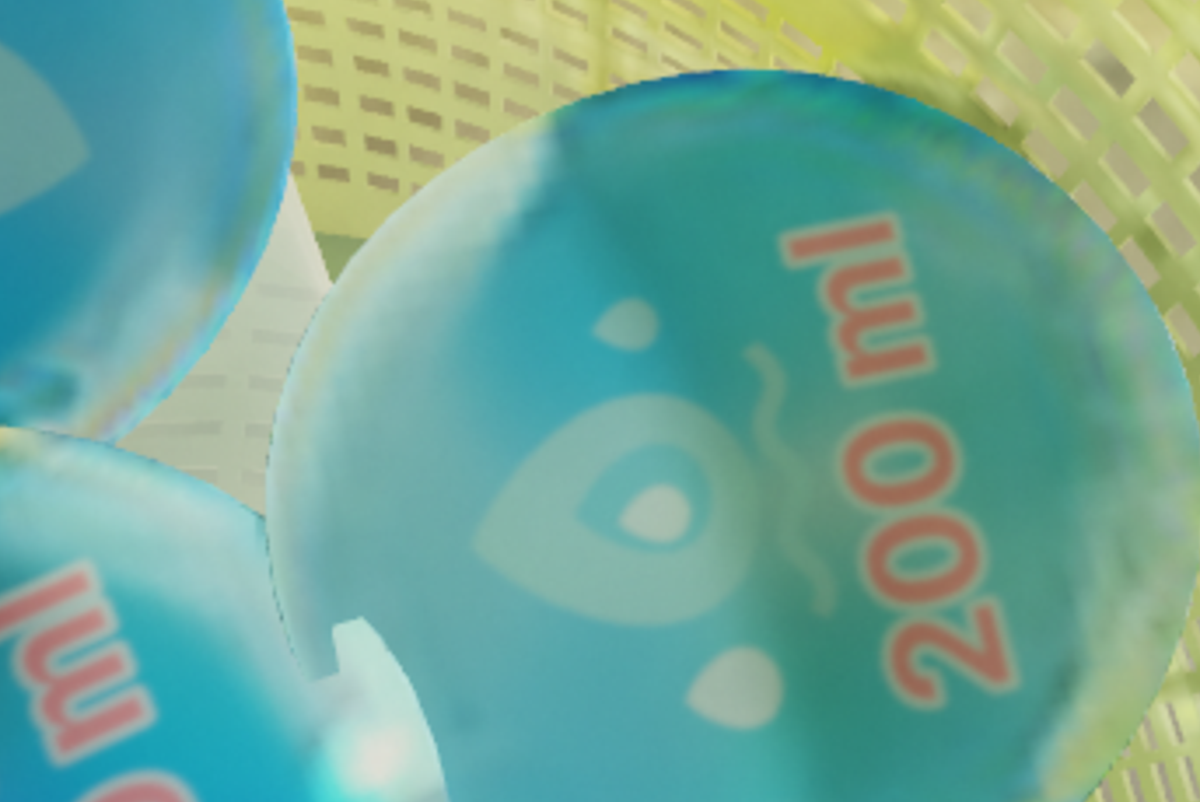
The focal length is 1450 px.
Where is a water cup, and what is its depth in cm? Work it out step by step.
Location: (879, 551)
Endpoints: (437, 749), (1100, 227)
Size in pixels = √((1100 − 437)² + (749 − 227)²) = 844 px
Real size ≈ 6.6 cm
Depth = focal length × real size / size in pixels = 1450 × 6.6 / 844 = 11.3 cm
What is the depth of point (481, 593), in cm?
11.0
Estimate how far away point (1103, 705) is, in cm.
11.2
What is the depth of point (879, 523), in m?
0.113
